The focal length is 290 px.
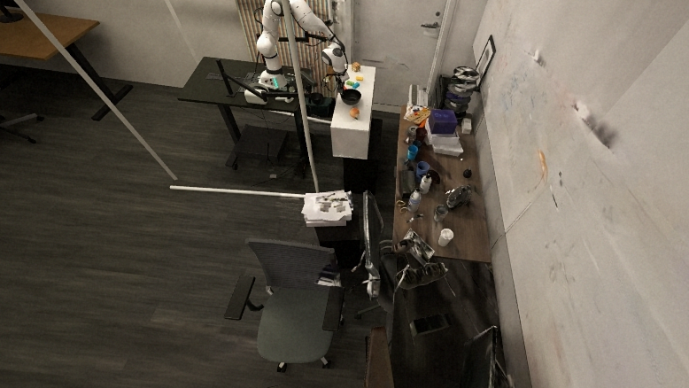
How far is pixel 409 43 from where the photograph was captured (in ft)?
10.211

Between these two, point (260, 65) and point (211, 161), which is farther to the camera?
point (211, 161)

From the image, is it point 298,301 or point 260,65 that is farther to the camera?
point 260,65

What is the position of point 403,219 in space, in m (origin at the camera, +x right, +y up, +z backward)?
(0.392, -0.170, -1.850)

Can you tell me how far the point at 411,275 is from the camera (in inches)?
58.32

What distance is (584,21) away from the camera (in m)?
1.120

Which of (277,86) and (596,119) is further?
(277,86)

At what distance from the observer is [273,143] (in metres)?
3.120

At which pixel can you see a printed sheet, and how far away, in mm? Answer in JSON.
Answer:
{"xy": [333, 205], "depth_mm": 2030}

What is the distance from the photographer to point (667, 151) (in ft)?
2.212

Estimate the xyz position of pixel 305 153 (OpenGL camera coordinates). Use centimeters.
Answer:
(-38.2, 40.8, -312.2)

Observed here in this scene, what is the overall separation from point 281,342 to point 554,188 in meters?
1.659

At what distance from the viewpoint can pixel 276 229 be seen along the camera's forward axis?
2.719 m

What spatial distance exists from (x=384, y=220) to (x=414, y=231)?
102.7 cm

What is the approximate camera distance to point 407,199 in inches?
76.58

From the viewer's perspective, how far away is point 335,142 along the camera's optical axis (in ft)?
7.904

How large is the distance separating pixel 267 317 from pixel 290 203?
1283mm

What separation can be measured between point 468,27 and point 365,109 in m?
1.409
